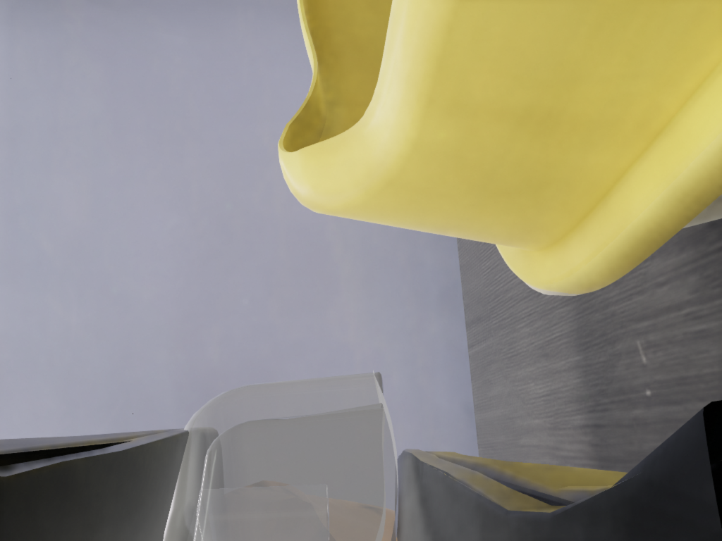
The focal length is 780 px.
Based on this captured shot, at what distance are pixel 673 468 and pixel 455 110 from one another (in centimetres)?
14.5

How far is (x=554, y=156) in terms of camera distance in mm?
171

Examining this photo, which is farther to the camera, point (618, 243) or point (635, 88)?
point (618, 243)

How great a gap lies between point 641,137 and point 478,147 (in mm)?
34

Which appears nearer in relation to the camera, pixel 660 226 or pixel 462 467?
pixel 462 467

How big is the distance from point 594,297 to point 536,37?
0.869 feet

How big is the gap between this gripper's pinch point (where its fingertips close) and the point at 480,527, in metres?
0.05

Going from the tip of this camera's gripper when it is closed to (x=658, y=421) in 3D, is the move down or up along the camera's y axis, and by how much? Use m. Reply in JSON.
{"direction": "down", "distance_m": 0.046}

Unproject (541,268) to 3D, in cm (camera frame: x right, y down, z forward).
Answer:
(5.2, -0.1, 22.5)

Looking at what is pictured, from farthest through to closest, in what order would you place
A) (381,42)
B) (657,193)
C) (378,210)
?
(381,42) > (378,210) > (657,193)

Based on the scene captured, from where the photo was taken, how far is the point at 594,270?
19.9 centimetres

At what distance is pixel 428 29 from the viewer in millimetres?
139

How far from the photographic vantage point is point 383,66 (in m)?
0.16

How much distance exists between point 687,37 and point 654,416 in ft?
0.76

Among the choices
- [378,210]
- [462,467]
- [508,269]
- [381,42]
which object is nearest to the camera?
[462,467]

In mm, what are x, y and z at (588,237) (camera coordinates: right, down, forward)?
(57, -8, 196)

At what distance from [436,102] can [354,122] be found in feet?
0.37

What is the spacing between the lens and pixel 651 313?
1.088 ft

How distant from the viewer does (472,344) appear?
22.53 inches

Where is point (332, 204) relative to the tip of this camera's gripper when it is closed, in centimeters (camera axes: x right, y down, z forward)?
(0.0, -3.5, 11.5)

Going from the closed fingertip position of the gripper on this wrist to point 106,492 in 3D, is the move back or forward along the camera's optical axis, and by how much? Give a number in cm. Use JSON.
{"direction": "back", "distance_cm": 3.7}

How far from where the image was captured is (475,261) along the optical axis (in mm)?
560

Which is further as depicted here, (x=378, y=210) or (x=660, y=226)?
(x=378, y=210)

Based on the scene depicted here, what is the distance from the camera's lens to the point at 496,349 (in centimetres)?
52.4

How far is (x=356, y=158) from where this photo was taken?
18.9cm

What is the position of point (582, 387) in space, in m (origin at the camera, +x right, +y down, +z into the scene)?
(0.114, 0.060, 0.399)

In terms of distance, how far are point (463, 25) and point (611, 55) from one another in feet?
0.09
